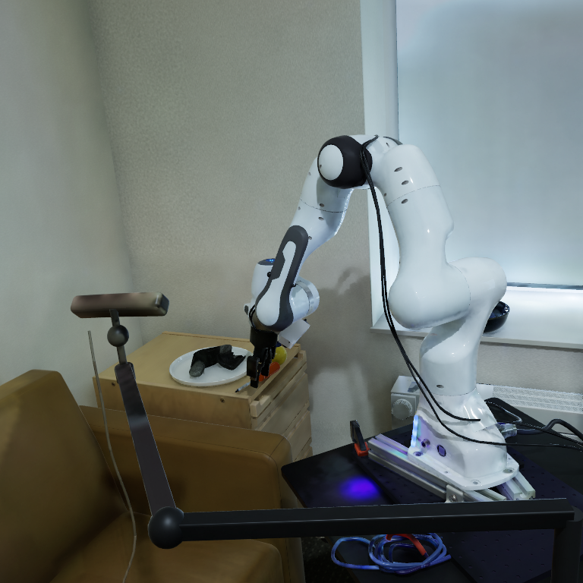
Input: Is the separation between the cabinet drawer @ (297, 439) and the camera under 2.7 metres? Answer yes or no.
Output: Yes
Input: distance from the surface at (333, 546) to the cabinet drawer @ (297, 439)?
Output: 0.88 metres
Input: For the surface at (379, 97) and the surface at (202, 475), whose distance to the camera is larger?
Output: The surface at (379, 97)
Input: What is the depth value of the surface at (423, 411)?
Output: 1.15 metres
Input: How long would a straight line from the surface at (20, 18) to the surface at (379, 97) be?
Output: 1.12 metres
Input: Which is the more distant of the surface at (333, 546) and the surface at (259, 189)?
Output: The surface at (259, 189)
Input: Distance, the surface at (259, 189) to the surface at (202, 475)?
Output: 0.93 metres
